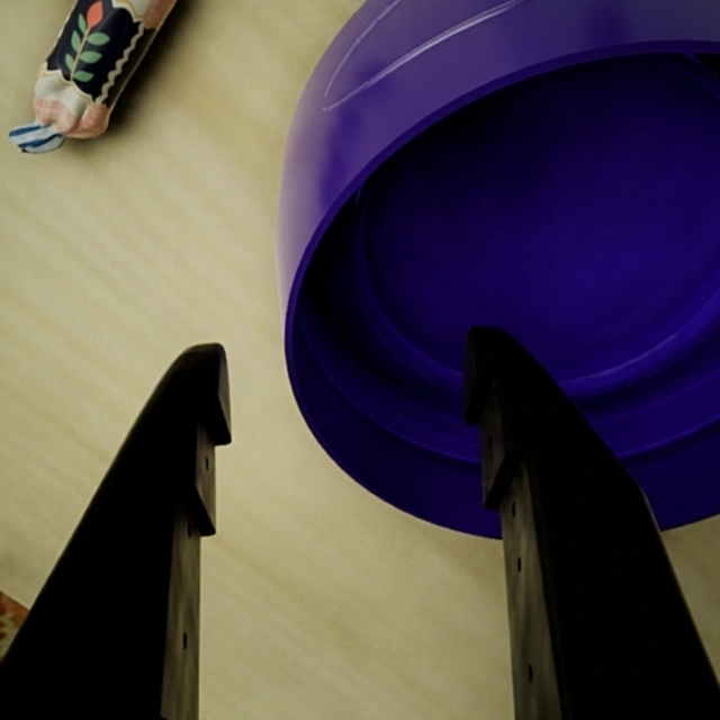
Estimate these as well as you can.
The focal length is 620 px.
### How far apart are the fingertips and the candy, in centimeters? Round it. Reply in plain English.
8 centimeters.

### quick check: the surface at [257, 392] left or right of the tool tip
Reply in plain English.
left

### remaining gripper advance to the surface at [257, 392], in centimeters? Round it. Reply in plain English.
Estimated 4 centimeters.

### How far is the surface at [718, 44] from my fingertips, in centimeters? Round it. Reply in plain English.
About 5 centimeters.

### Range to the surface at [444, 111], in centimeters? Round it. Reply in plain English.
That's 6 centimeters.

